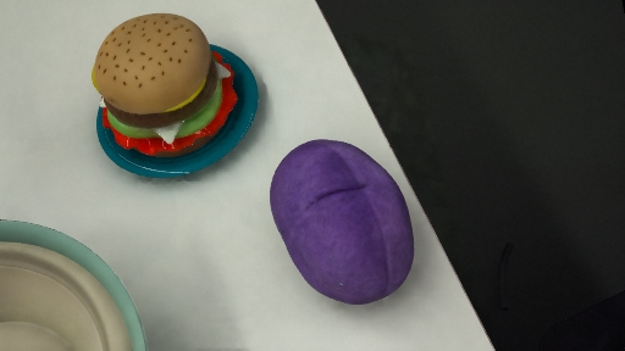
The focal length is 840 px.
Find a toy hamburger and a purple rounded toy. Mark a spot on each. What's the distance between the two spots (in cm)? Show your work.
Toy hamburger: pixel (149, 93), depth: about 44.5 cm
Purple rounded toy: pixel (330, 185), depth: about 39.9 cm
Gap in the image plane: about 10.7 cm
Depth gap = 44.5 - 39.9 = 4.6 cm
Total distance = sqrt(gap in the image plane^2 + depth gap^2) = sqrt(10.7^2 + 4.6^2) = 11.6 cm
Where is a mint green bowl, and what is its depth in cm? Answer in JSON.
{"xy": [65, 246], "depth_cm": 37.7}
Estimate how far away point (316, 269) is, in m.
0.407
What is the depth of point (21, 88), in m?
0.540
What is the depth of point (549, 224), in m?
1.300
